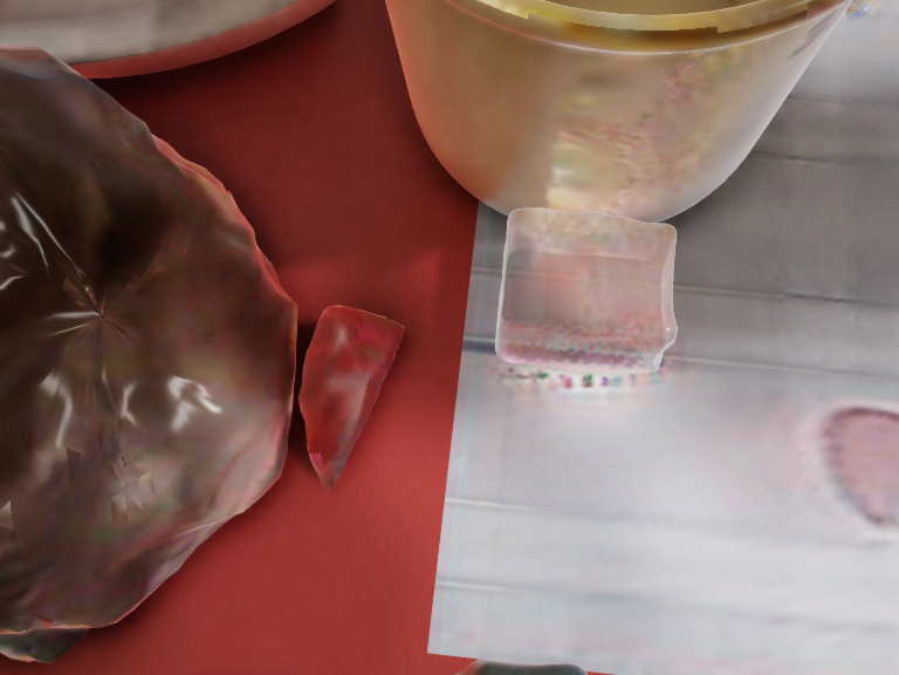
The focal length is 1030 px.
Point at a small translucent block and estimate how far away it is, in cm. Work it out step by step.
Location: (583, 320)
Endpoints: (501, 282), (673, 298)
Apparent size = √((673 − 501)² + (298 − 282)²) = 173 px
True size ≈ 3.3 cm
Depth = focal length × true size / apparent size = 1030 × 3.3 / 173 = 19.6 cm
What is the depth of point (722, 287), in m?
0.22
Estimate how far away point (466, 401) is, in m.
0.21
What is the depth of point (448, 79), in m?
0.19
